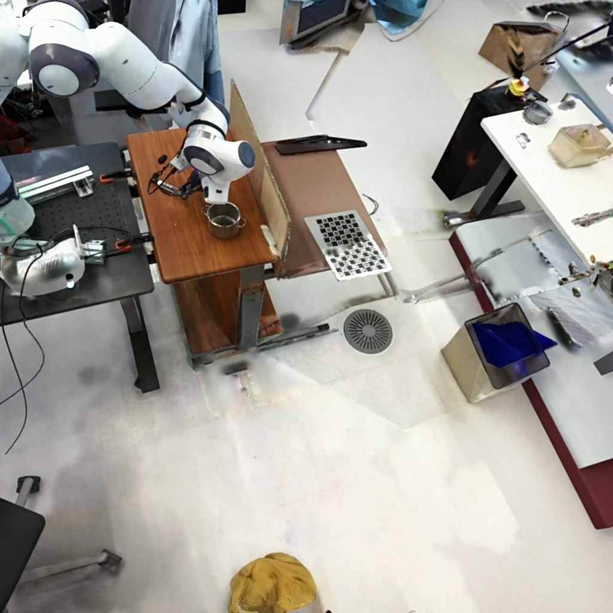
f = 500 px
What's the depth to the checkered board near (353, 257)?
5.4 feet.

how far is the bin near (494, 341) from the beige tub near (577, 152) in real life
2.7 feet.

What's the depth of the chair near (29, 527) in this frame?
4.2 feet.

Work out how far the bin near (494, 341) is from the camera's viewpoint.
6.8 feet.

